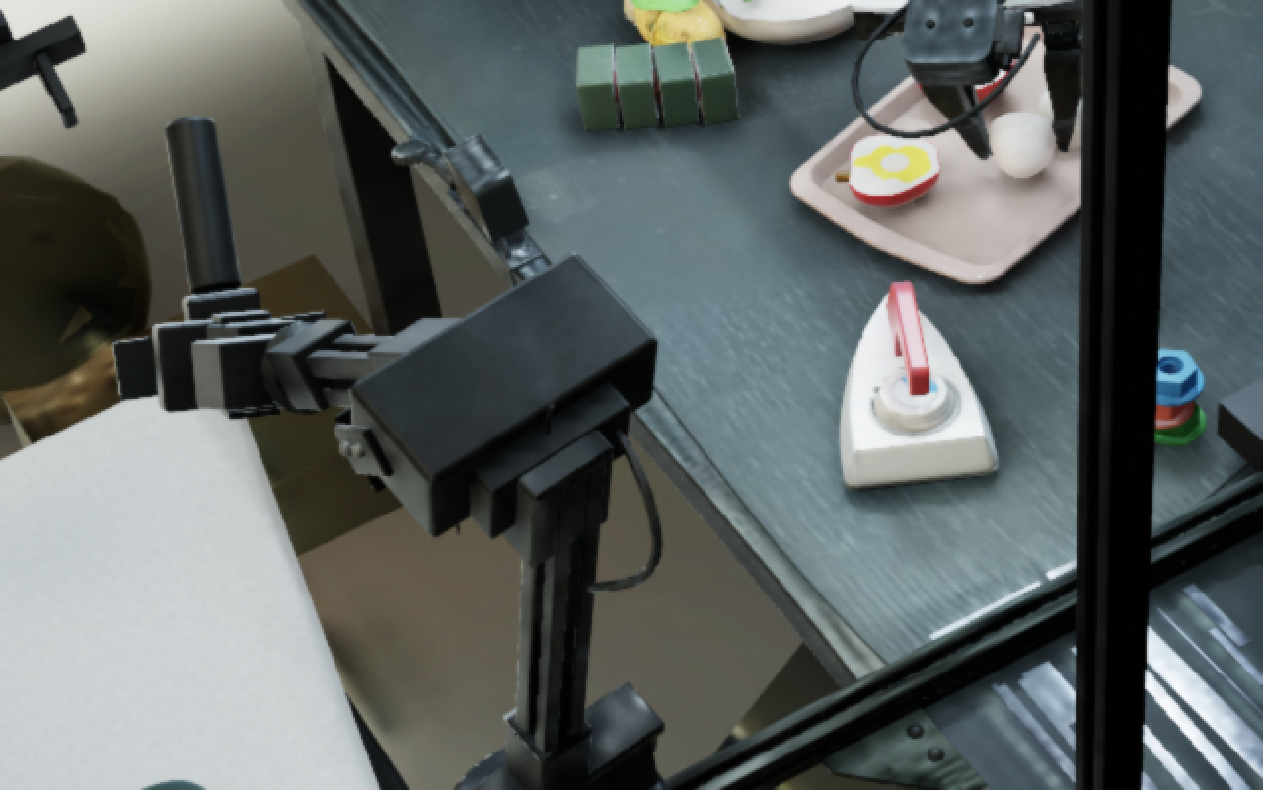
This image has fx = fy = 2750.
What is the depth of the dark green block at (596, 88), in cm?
160.4
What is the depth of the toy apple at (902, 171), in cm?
154.5
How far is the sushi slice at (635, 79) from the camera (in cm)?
164.3
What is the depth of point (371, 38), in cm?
173.7
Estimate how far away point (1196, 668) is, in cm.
131.7
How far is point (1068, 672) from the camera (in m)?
1.324
